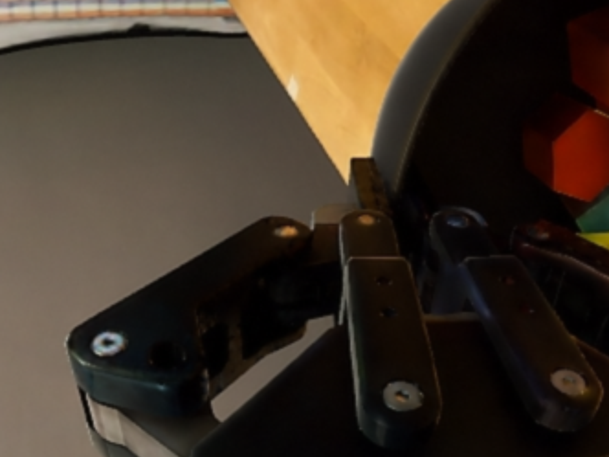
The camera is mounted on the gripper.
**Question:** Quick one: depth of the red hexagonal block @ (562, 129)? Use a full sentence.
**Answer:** Relative to the camera, the red hexagonal block @ (562, 129) sits at a depth of 20.1 centimeters.

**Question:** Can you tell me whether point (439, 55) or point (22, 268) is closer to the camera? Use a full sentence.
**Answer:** Measured from the camera, the closer of point (439, 55) and point (22, 268) is point (439, 55).

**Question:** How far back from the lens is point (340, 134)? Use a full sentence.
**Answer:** The range from the camera to point (340, 134) is 54.1 centimeters.

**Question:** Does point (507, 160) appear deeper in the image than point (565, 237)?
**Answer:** Yes

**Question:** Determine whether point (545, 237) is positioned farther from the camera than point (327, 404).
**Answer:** Yes

